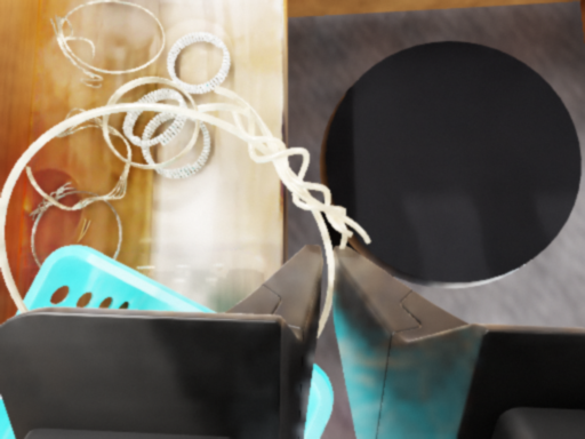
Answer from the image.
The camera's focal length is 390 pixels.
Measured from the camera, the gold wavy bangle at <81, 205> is 0.36 m away.
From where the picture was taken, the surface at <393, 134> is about 0.60 m away.
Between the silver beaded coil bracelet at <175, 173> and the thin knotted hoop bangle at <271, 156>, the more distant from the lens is the silver beaded coil bracelet.
